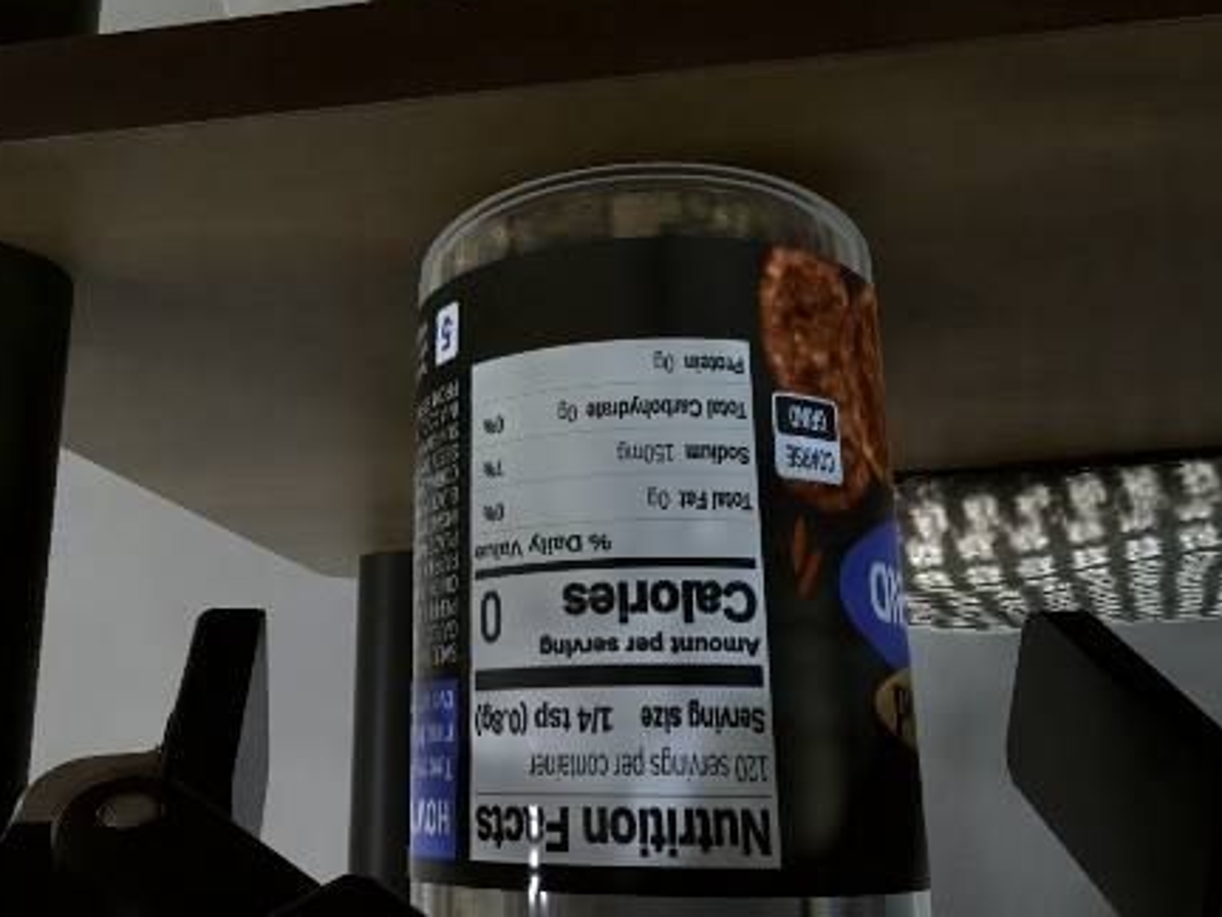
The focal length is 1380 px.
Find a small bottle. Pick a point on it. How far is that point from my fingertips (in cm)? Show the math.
Where the fingertips would meet: pixel (623, 631), depth ≈ 16.9 cm
Small bottle: pixel (742, 488), depth ≈ 12.9 cm
Ahead = object depth − fingertip depth = 12.9 − 16.9 = -4.0 cm
Right of the fingertips ≈ 0.5 cm
Down from the fingertips ≈ -2.2 cm
Distance = √(ahead² + right² + down²) = √((-4.0)² + 0.5² + (-2.2)²) = 4.6 cm
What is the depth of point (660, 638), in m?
0.125
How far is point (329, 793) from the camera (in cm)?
51.1
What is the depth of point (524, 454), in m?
0.135
